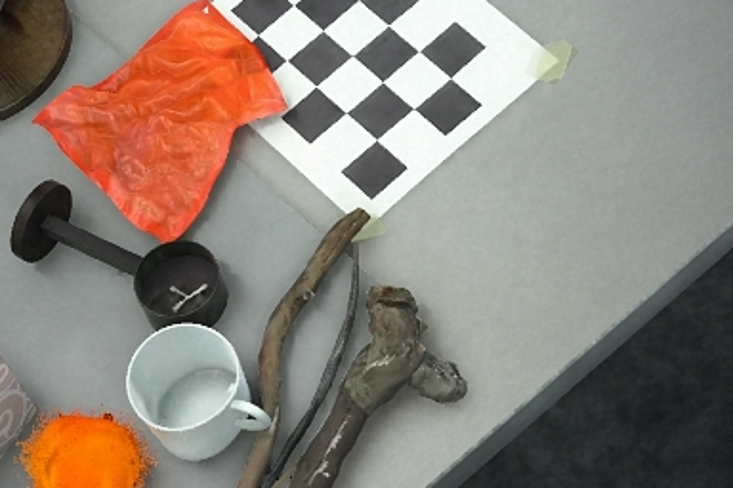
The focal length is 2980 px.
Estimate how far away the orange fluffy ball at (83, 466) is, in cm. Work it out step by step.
Physical size: about 9.6 cm
Endpoints: (29, 463), (150, 471)
Apparent size = sqrt((150 - 29)^2 + (471 - 463)^2) = 121 px
Distance from the camera = focal length * physical size / apparent size = 2980 * 9.6 / 121 = 236.4 cm
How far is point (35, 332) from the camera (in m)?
2.431
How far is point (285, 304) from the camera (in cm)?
235.5
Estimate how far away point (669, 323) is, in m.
3.133
